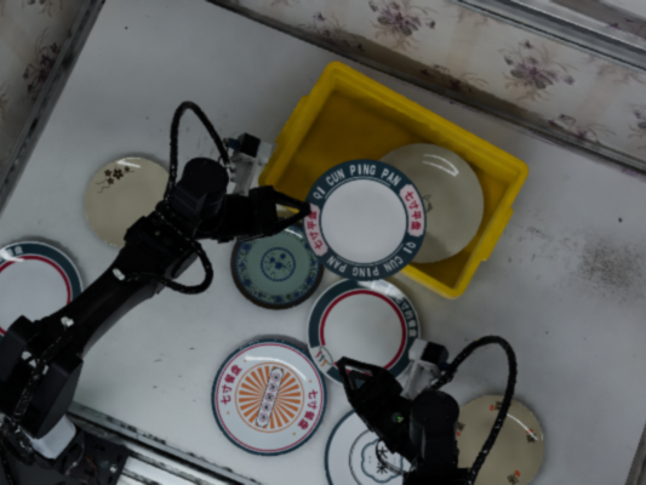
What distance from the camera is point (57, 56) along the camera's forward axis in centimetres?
164.8

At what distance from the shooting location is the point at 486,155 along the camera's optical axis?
1.48 meters

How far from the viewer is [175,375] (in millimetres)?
1482

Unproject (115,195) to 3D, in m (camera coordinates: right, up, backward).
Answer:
(-0.344, 0.077, -1.534)

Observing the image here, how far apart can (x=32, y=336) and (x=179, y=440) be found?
1.551ft

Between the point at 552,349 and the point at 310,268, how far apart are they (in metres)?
0.41

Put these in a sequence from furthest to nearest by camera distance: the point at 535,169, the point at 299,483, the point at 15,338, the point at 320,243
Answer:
the point at 535,169, the point at 299,483, the point at 320,243, the point at 15,338

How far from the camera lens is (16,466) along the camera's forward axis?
1449 millimetres

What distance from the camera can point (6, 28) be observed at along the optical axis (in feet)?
4.72

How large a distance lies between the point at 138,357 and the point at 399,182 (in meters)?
0.51

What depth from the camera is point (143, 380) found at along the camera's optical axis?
1.48m

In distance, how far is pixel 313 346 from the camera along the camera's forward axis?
147.2cm

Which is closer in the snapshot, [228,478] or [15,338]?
[15,338]

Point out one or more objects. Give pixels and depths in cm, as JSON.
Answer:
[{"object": "white plate", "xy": [373, 201], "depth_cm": 137.3}]

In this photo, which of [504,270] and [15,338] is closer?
[15,338]

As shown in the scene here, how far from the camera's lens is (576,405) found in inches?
58.07

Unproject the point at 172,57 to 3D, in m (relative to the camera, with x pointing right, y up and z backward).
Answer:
(-0.258, 0.318, -1.587)

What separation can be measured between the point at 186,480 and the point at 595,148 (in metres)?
0.87
